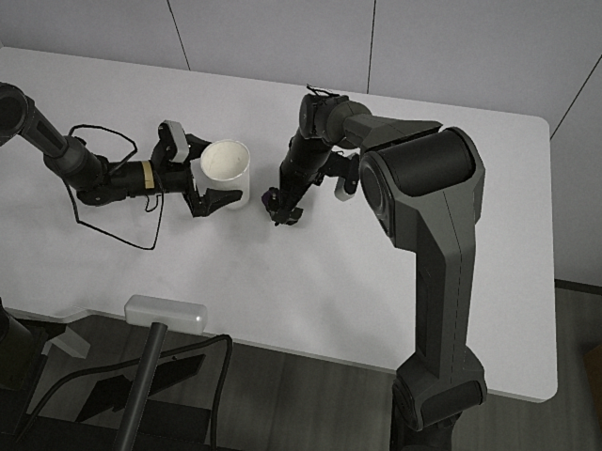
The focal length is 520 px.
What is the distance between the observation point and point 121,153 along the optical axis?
1.043 metres

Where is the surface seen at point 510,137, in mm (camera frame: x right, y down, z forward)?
(414, -174, 1033)

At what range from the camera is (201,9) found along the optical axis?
1009 mm

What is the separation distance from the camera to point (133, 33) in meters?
1.100

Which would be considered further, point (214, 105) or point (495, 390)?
point (214, 105)

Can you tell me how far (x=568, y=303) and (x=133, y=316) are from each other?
151.2 centimetres

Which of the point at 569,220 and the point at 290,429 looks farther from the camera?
the point at 290,429

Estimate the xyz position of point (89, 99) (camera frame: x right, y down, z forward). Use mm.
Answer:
(-453, -272, 1121)

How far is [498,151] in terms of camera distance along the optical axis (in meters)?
1.016

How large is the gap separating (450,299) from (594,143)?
2.658ft

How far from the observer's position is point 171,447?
0.737 meters

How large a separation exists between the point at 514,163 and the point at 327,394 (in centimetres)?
86.4

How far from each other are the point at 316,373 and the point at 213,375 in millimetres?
305

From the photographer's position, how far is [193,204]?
83.8 centimetres

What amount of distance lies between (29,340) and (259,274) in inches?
14.26

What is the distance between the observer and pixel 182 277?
2.960 ft

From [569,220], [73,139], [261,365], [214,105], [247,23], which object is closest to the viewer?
[73,139]

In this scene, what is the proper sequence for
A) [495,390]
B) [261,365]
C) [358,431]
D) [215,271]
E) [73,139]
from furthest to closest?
1. [261,365]
2. [358,431]
3. [215,271]
4. [495,390]
5. [73,139]

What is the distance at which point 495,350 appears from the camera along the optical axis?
2.695ft

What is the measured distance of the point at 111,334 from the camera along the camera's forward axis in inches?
64.10

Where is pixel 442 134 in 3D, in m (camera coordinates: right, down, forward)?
(0.128, -0.082, 0.470)

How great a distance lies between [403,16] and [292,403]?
3.538 feet

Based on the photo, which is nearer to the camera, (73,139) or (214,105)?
(73,139)
